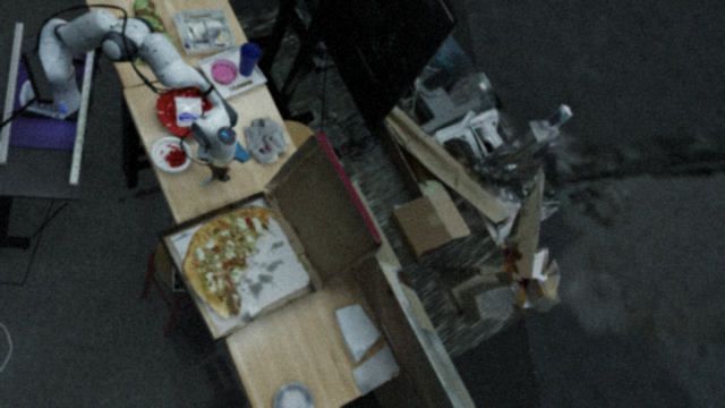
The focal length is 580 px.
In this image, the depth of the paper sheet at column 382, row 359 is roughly 2.33 m.
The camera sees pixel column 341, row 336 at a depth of 2.30 m.
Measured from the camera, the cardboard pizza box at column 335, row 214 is 2.18 m away.
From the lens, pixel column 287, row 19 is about 3.20 m away.
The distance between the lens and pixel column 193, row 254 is 2.21 m.
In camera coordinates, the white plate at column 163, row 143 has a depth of 2.33 m.
